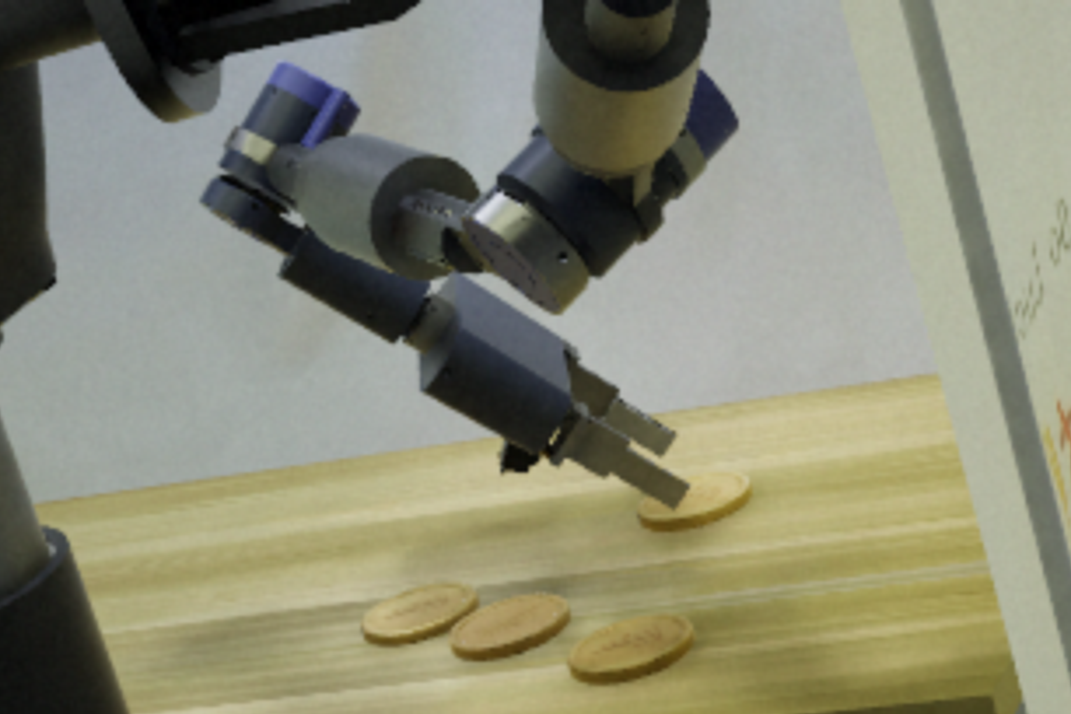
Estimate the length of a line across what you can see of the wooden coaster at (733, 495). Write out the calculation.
Actual span ≈ 7.7 cm
Edges: (637, 520), (750, 483)
Apparent span = √((750 − 637)² + (520 − 483)²) = 119 px
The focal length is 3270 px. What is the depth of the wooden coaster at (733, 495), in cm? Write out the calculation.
Depth = focal length × actual span ÷ apparent span = 3270 × 7.7 ÷ 119 = 211.6 cm
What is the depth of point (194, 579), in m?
2.25
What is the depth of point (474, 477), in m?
2.29
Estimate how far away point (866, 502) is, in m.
2.04
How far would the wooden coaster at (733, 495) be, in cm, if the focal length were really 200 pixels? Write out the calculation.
Depth = focal length × actual span ÷ apparent span = 200 × 7.7 ÷ 119 = 12.9 cm
